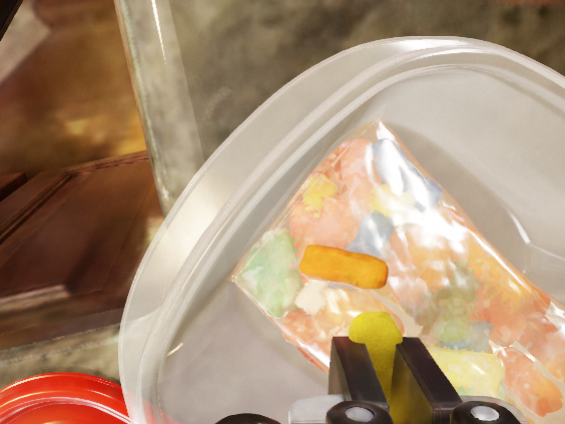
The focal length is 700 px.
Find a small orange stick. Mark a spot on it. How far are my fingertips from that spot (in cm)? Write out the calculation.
Where the fingertips would meet: pixel (371, 375), depth ≈ 16.9 cm
Small orange stick: pixel (325, 269), depth ≈ 23.3 cm
Forward = object depth - fingertip depth = 23.3 - 16.9 = 6.4 cm
Right of the fingertips ≈ -0.5 cm
Down from the fingertips ≈ -2.4 cm
Distance = √(forward² + right² + down²) = √(6.4² + (-0.5)² + (-2.4)²) = 6.9 cm
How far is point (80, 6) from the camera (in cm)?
109.6
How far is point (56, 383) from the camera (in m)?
0.27
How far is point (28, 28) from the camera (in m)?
1.10
